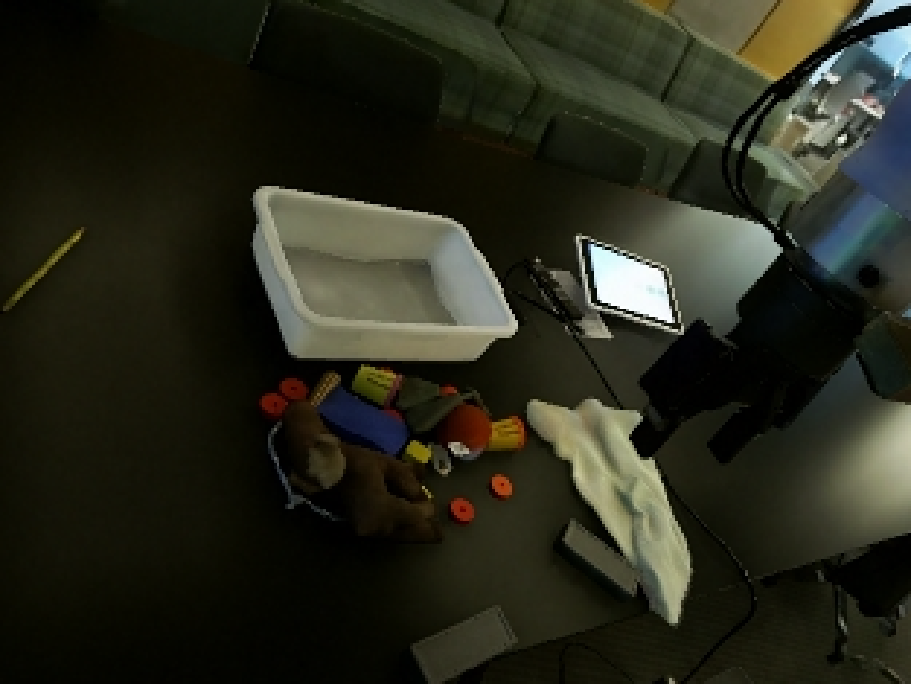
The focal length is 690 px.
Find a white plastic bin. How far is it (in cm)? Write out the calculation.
Pixel: (318, 301)
Edges: (259, 273), (491, 273)
Size in the image = 491 - 259 = 232 px
Actual size ~ 35.8 cm
Depth = focal length * actual size / size in the image = 690 * 35.8 / 232 = 106.5 cm
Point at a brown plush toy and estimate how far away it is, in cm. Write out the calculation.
Pixel: (397, 525)
Edges: (285, 440), (445, 531)
Size in the image = sqrt((445 - 285)**2 + (531 - 440)**2) = 184 px
Actual size ~ 21.8 cm
Depth = focal length * actual size / size in the image = 690 * 21.8 / 184 = 81.8 cm
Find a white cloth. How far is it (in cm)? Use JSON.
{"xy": [662, 560], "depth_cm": 98.9}
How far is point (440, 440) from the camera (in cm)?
94.0
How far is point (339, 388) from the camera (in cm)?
91.1
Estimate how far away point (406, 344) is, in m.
0.993
